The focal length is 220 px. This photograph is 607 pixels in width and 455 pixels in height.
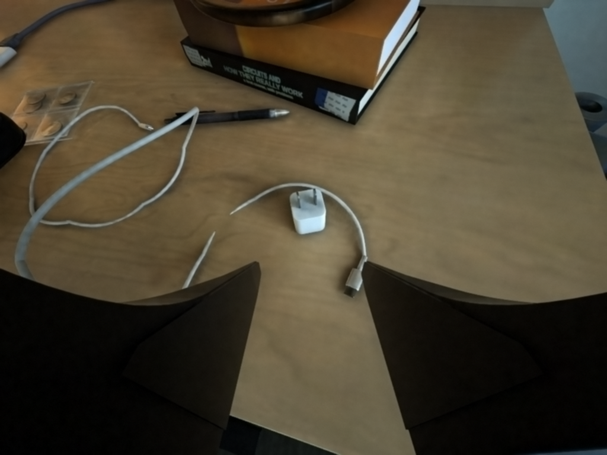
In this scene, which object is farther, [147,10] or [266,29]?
[147,10]

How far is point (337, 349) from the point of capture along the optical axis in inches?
6.16

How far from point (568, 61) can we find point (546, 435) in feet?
3.20

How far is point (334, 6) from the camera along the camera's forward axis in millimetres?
197

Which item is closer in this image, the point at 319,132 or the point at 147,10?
the point at 319,132

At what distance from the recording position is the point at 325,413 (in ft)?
0.47

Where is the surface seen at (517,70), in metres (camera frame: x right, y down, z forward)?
(0.254, -0.186, 0.266)

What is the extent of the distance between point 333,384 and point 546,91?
37.1 cm

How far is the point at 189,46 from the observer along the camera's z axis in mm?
287

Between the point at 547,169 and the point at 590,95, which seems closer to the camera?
the point at 547,169

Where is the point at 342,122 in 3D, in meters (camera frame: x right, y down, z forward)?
(0.044, -0.116, 0.249)

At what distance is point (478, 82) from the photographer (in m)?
0.26

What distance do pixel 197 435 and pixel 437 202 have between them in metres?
0.22

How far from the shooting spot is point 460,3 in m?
0.33

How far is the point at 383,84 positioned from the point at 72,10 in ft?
1.96

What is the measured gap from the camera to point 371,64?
0.20m

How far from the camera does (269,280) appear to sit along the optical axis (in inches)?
7.09
